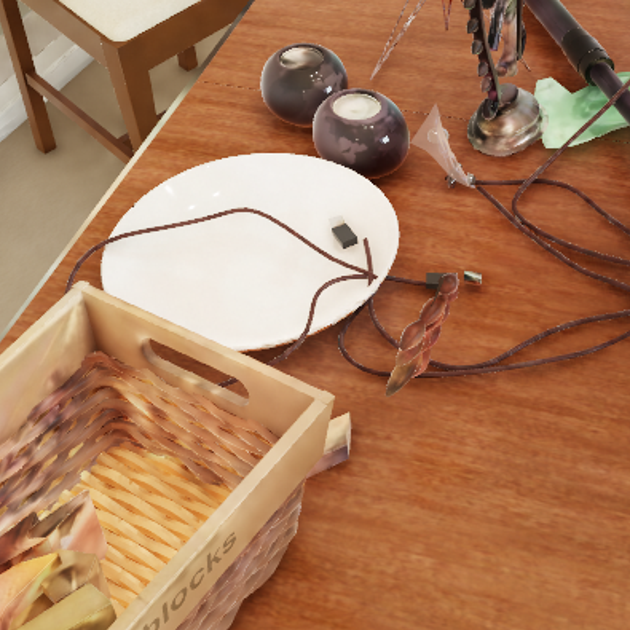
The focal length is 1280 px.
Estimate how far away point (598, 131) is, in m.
1.070
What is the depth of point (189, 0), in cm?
190.9
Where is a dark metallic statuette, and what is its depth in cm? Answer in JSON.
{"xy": [504, 102], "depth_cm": 105.2}
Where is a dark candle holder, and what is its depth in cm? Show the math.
Pixel: (316, 77)
Endpoints: (271, 111), (331, 51)
Size in the image = √((331 - 271)² + (111 - 51)²) = 85 px
Physical size ≈ 7.2 cm
Distance = focal length × physical size / size in the image = 1280 × 7.2 / 85 = 108.4 cm
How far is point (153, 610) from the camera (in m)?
0.638
